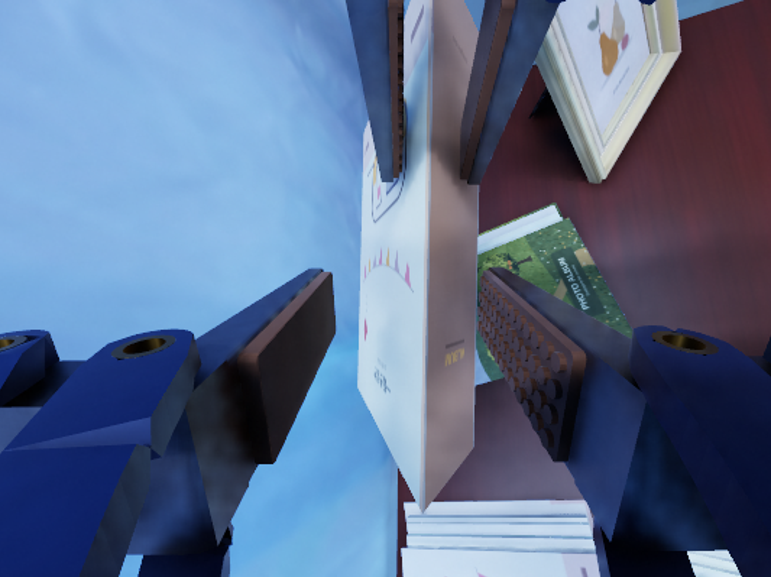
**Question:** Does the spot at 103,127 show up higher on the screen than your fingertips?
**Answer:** Yes

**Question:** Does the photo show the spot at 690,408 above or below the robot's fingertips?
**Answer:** Below

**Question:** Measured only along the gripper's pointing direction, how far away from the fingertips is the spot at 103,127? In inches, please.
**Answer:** 1.7 inches

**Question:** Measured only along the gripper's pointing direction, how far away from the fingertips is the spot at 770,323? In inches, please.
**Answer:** 5.7 inches

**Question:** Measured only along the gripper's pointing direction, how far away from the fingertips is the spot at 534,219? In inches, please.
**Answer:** 10.3 inches

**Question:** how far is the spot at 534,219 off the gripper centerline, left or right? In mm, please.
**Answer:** 146 millimetres right

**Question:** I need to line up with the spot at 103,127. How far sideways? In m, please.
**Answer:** 0.119 metres left

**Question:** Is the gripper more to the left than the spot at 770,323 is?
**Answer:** Yes

